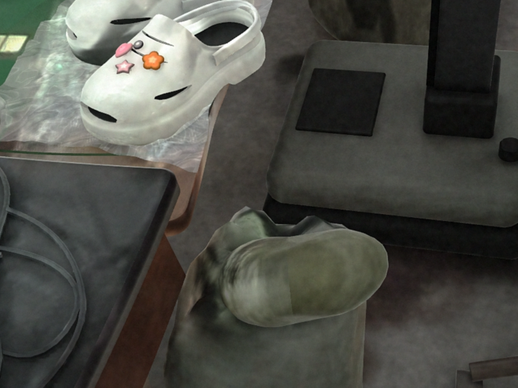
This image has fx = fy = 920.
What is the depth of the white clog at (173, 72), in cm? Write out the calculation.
Real size ~ 11.4 cm
Opposite edges: (141, 30), (202, 109)
Apparent size = sqrt((202 - 141)**2 + (109 - 30)**2) = 100 px
Distance from the camera = focal length * real size / apparent size = 920 * 11.4 / 100 = 104.9 cm
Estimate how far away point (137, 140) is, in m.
1.020
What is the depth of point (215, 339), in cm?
94.5
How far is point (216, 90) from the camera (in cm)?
106.8
